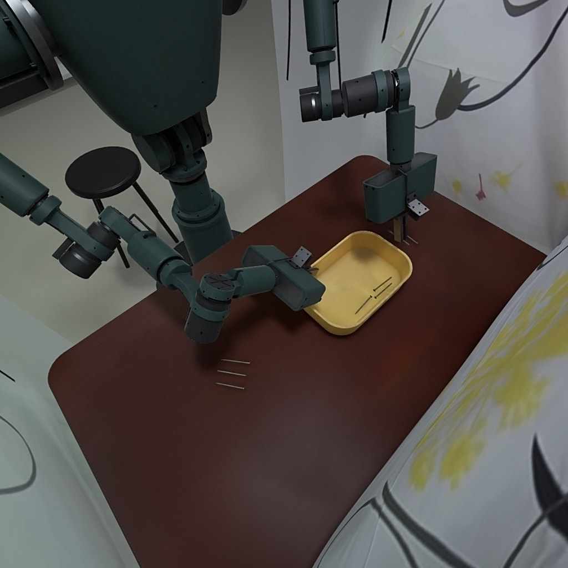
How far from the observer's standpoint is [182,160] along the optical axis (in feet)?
2.761

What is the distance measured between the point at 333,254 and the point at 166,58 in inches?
19.30

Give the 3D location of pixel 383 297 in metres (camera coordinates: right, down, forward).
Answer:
(0.220, 0.029, 0.749)

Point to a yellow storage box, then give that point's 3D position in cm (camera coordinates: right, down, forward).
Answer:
(357,253), at (17.7, -7.4, 81.5)

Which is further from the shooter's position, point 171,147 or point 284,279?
point 171,147

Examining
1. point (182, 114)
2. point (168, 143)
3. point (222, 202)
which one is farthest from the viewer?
point (222, 202)

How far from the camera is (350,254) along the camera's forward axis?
2.667ft

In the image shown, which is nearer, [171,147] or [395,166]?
[395,166]

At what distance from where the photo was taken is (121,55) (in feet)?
1.795

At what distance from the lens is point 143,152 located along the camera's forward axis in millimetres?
804

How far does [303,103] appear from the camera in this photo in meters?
0.782

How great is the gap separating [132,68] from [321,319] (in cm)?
55.8

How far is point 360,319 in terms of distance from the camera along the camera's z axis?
0.721 metres

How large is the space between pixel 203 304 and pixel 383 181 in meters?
0.378

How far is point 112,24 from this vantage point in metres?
0.510

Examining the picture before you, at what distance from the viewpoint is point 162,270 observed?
1.775 ft

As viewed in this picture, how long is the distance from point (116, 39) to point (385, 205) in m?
0.512

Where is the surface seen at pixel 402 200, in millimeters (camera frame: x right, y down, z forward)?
(220, -155, 629)
